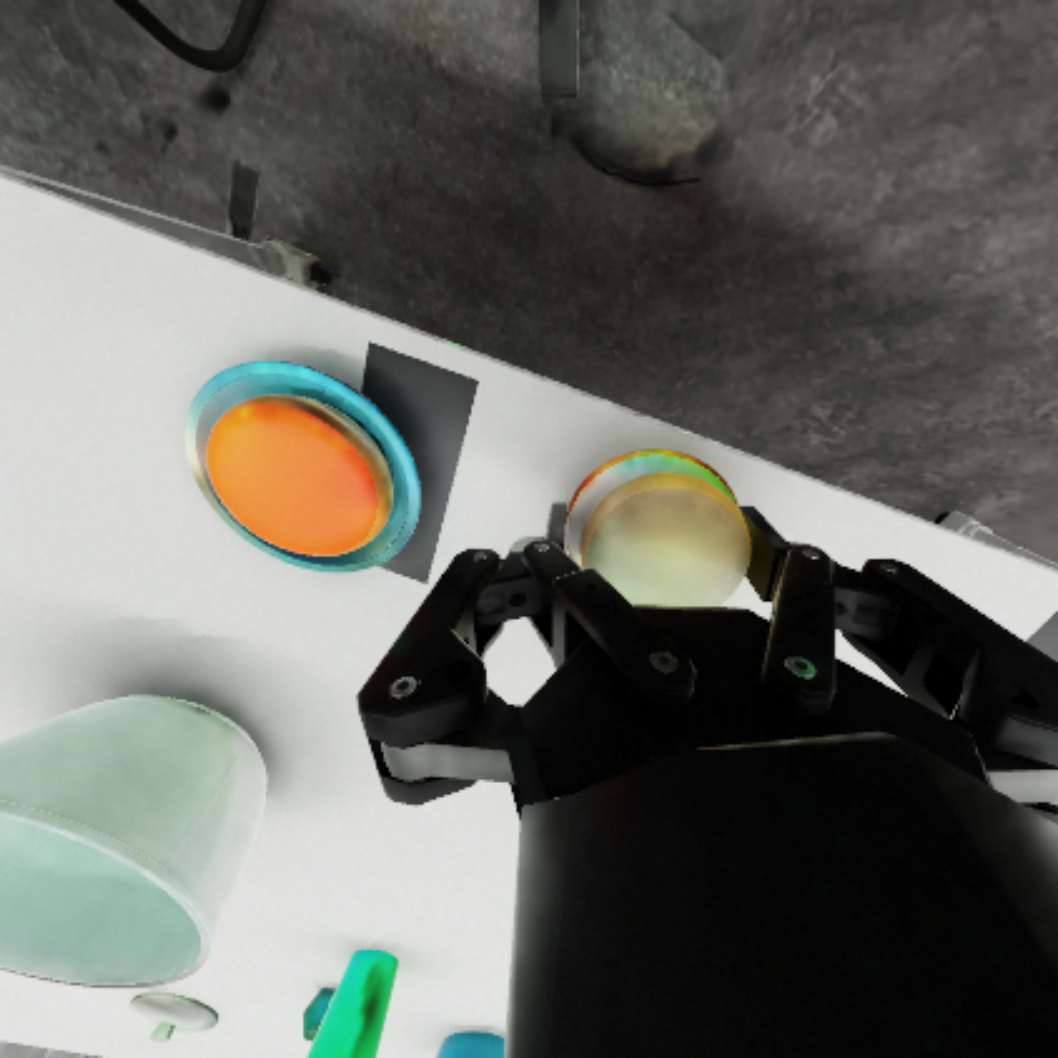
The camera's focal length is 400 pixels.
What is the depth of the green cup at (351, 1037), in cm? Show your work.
Actual size ≈ 5.2 cm
Edge pixels: (321, 1023), (378, 1049)
Size in the image = √((378 − 321)² + (1049 − 1023)²) = 63 px
Distance = focal length × actual size ÷ size in the image = 400 × 5.2 ÷ 63 = 33.0 cm
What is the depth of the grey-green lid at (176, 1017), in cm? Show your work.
Actual size ≈ 8.4 cm
Edge pixels: (136, 1017), (217, 1017)
Size in the image = 217 − 136 = 81 px
Distance = focal length × actual size ÷ size in the image = 400 × 8.4 ÷ 81 = 41.5 cm
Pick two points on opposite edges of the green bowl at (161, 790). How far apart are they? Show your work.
Actual size ≈ 16.1 cm
Edge pixels: (96, 702), (96, 987)
Size in the image = 987 − 702 = 285 px
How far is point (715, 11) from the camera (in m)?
0.681
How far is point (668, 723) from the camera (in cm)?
7.1
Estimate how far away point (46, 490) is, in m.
0.192
